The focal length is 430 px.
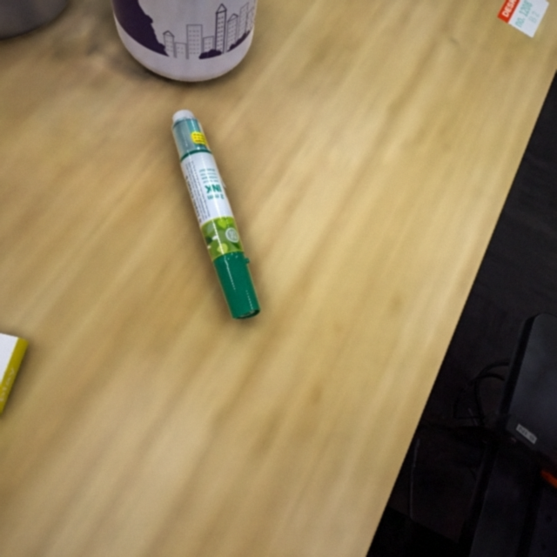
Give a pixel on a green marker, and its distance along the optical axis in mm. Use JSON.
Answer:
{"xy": [200, 180], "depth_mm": 250}

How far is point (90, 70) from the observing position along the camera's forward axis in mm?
282

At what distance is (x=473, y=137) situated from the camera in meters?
0.321

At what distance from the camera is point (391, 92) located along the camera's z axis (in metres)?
0.320

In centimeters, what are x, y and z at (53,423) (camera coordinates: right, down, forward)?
(-11.3, 7.3, 21.8)

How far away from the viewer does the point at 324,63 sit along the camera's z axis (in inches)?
12.49

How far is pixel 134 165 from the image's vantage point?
0.267 meters

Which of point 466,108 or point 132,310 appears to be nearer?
point 132,310

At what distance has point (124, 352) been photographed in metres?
0.234

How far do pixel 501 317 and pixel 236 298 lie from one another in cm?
127.6

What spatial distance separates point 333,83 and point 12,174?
21.9cm

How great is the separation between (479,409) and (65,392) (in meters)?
1.209

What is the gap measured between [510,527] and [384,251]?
312 millimetres

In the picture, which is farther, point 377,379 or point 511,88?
point 511,88

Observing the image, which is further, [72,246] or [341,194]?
[341,194]

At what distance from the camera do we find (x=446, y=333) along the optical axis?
270mm

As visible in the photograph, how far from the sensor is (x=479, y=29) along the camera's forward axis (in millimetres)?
356

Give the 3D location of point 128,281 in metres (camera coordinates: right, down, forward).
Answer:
(-0.085, 0.002, 0.246)
